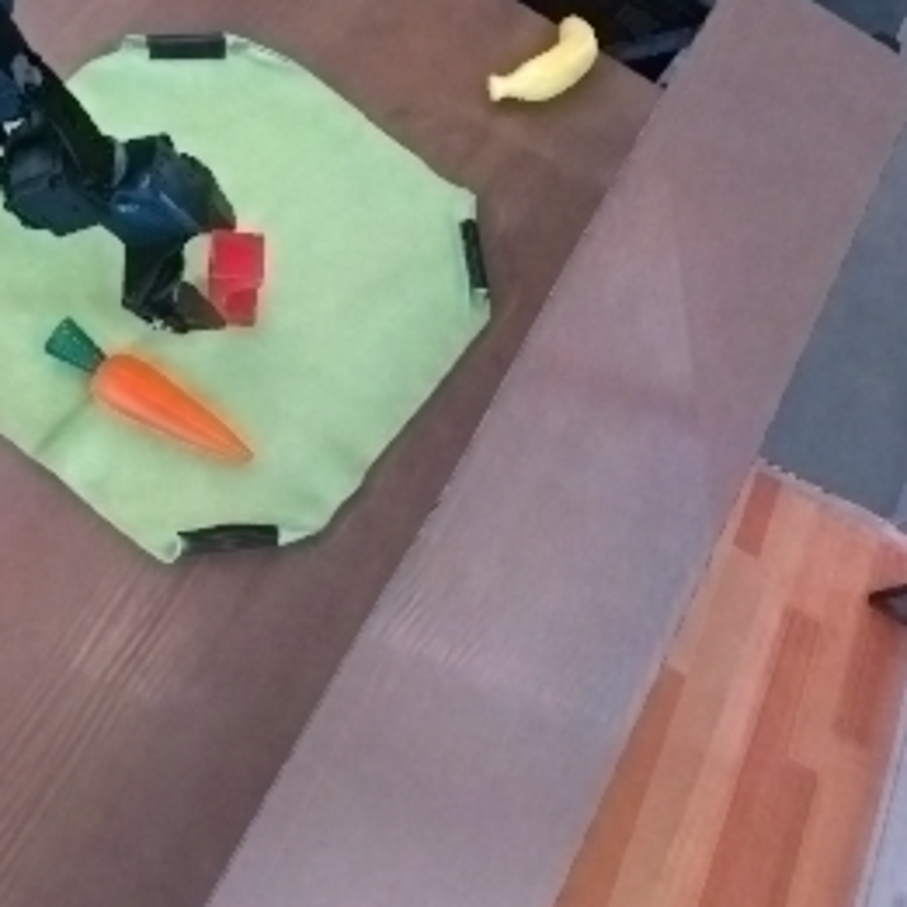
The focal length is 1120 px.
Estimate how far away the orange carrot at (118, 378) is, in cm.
59.2
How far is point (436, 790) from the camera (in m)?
0.452
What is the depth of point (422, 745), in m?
0.457
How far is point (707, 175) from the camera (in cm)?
62.1
